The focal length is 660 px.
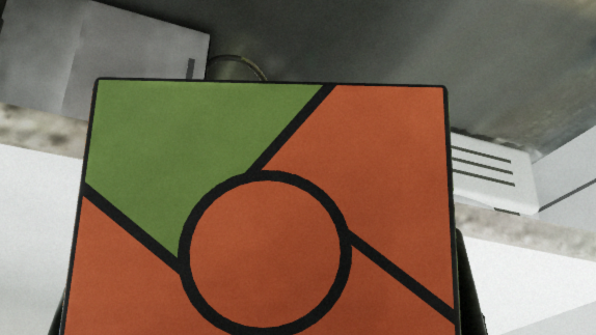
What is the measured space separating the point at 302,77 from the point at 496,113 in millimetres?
316

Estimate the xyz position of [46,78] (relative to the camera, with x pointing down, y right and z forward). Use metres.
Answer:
(-0.046, -0.131, 0.353)

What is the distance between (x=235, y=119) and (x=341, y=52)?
829 mm

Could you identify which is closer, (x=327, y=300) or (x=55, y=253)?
(x=327, y=300)

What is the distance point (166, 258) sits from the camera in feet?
0.319

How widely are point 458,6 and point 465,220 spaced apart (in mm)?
651

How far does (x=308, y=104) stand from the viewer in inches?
4.16

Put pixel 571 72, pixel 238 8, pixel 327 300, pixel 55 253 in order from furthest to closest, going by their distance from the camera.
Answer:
pixel 571 72, pixel 238 8, pixel 55 253, pixel 327 300

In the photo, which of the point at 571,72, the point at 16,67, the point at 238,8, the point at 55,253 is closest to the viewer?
the point at 16,67

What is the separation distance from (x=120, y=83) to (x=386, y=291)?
5.3 centimetres

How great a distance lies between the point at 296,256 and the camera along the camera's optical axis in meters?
0.097

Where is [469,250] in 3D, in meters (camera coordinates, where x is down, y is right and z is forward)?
(0.030, 0.062, 0.234)

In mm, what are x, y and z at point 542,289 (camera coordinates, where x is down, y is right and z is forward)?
(52, 103, 270)

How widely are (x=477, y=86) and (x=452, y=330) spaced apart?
91.9 cm

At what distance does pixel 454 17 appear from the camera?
2.751 ft

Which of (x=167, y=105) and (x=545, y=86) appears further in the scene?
(x=545, y=86)

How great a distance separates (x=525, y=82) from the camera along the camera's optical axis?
95.0cm

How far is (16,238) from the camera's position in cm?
24.5

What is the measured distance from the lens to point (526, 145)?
1108mm

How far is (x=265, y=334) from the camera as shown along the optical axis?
93mm

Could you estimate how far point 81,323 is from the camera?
0.094 metres

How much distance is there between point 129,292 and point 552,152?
1.127 metres

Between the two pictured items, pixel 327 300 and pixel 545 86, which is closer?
pixel 327 300
